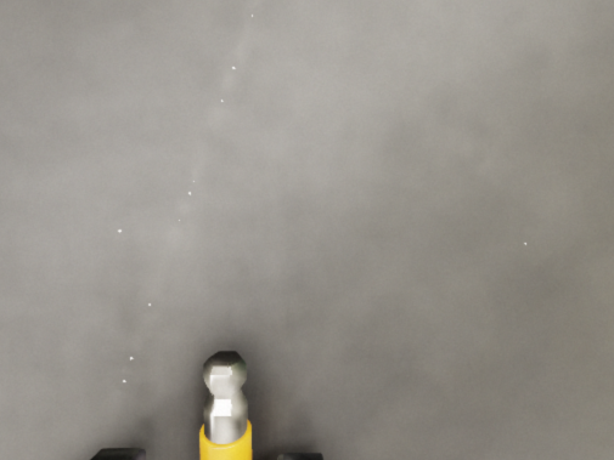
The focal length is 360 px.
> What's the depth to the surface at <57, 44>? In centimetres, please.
It's about 4.9 cm away.
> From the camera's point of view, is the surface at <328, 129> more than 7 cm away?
No.
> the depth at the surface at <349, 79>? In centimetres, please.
Depth: 5.0 cm.
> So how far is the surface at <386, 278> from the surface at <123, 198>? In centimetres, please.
Approximately 4.1 cm.
